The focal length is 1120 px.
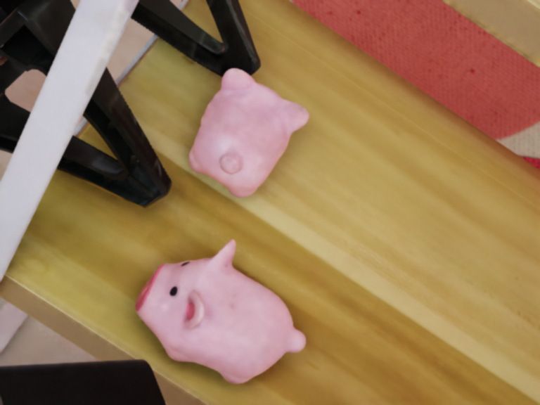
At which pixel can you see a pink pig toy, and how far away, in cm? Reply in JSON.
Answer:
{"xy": [192, 311], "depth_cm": 32.6}

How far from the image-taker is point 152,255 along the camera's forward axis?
36.5 cm

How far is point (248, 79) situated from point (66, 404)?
183mm

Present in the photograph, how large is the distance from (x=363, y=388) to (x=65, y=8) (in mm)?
156

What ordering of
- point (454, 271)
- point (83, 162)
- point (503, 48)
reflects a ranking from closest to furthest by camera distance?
1. point (83, 162)
2. point (454, 271)
3. point (503, 48)

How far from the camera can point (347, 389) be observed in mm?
368

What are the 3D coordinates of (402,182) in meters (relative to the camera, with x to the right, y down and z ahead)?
(0.052, -0.008, 0.441)

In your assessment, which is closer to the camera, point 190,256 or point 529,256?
point 190,256

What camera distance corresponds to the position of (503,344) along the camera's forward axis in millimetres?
413

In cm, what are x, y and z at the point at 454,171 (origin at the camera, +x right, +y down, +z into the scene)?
(7.6, -1.3, 46.0)

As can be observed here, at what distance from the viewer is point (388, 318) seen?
0.395 metres

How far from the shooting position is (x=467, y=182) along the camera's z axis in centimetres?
45.9

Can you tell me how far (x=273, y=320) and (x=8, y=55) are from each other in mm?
110

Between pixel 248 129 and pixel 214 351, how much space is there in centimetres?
8.4

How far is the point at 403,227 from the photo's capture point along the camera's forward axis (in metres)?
0.426

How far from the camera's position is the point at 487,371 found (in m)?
0.401

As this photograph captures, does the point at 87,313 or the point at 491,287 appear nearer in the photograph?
the point at 87,313

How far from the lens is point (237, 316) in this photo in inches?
13.13
